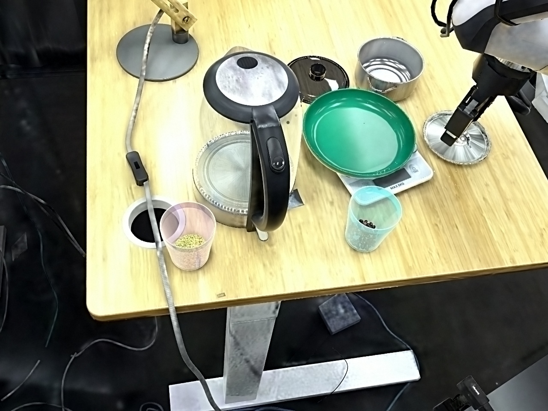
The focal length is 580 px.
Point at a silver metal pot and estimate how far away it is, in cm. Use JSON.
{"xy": [390, 77], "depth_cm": 107.8}
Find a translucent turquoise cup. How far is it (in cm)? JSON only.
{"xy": [373, 198], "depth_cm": 85.6}
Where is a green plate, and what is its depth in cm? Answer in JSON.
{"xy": [341, 139], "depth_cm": 95.2}
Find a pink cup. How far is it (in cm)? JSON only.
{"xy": [177, 217], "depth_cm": 81.1}
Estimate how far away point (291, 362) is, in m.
1.58
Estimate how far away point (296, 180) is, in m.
0.93
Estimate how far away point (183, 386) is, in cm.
149.5
